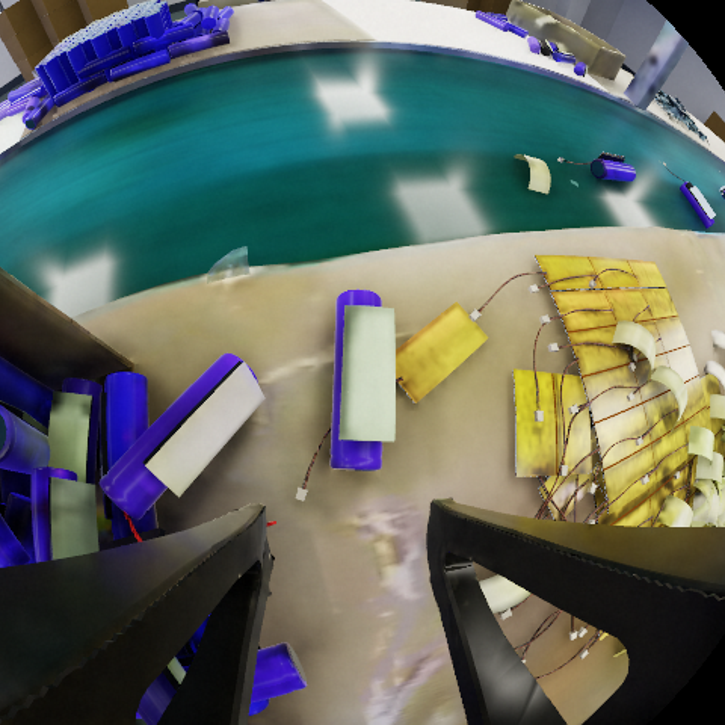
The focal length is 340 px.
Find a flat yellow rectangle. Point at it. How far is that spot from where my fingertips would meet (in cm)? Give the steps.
Where the fingertips would meet: pixel (348, 529), depth ≈ 7.0 cm
Flat yellow rectangle: pixel (441, 352), depth ≈ 13.7 cm
Ahead = object depth - fingertip depth = 13.7 - 7.0 = 6.7 cm
Right of the fingertips ≈ 4.6 cm
Down from the fingertips ≈ -4.2 cm
Distance = √(ahead² + right² + down²) = √(6.7² + 4.6² + (-4.2)²) = 9.1 cm
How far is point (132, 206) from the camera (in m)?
0.181
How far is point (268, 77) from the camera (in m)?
0.231
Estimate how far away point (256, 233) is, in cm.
17.1
